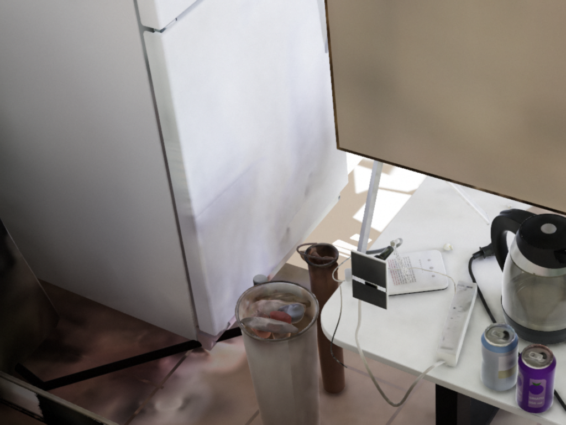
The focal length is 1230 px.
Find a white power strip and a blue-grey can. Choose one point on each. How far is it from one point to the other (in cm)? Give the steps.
White power strip: at (450, 330), depth ≈ 230.9 cm
Blue-grey can: at (494, 353), depth ≈ 215.8 cm
Gap across the image ≈ 6.3 cm
Depth gap = 230.9 − 215.8 = 15.1 cm
Total distance = √(gap across the image² + depth gap²) = √(6.3² + 15.1²) = 16.4 cm
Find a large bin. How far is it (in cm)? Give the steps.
Location: (281, 328)
Edge pixels: (246, 353), (317, 352)
Apparent size = √((317 − 246)² + (353 − 352)²) = 71 px
Actual size ≈ 17.2 cm
Distance from the camera = focal length × actual size / apparent size = 1230 × 17.2 / 71 = 298.0 cm
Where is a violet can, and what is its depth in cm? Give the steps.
Location: (532, 400)
Edge pixels: (533, 413), (538, 344)
Apparent size = √((538 − 533)² + (413 − 344)²) = 69 px
Actual size ≈ 12.7 cm
Distance from the camera = focal length × actual size / apparent size = 1230 × 12.7 / 69 = 226.4 cm
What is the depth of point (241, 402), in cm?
325.4
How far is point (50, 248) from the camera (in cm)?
353.1
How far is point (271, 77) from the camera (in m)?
3.193
